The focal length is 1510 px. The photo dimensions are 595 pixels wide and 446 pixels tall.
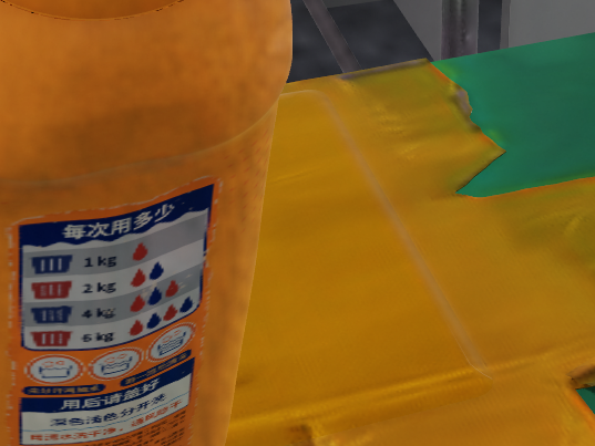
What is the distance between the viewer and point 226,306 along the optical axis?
366mm

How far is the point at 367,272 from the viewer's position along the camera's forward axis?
79.1cm

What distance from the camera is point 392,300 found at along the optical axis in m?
0.771

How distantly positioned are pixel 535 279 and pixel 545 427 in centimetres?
11.1

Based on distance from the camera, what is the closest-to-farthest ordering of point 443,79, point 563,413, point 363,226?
point 563,413 → point 363,226 → point 443,79

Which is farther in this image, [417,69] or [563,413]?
[417,69]

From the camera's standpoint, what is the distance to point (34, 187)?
28.9cm

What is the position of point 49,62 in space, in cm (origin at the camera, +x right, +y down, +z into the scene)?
(-4.3, -2.8, 26.1)

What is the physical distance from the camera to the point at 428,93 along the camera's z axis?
947 mm

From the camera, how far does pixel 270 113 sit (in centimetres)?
31.2

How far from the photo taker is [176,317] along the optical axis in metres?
0.354

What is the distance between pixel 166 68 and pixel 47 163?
3.0cm

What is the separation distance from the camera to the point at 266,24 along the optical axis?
28.3cm

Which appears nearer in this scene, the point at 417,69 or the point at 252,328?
the point at 252,328

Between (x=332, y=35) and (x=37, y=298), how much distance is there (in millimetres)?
1825

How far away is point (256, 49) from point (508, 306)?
50.8cm

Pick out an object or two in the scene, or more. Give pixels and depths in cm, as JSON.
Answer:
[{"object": "orange bottle", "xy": [49, 70], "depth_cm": 26.1}]

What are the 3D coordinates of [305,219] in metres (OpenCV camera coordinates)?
(0.004, -0.002, 0.832)
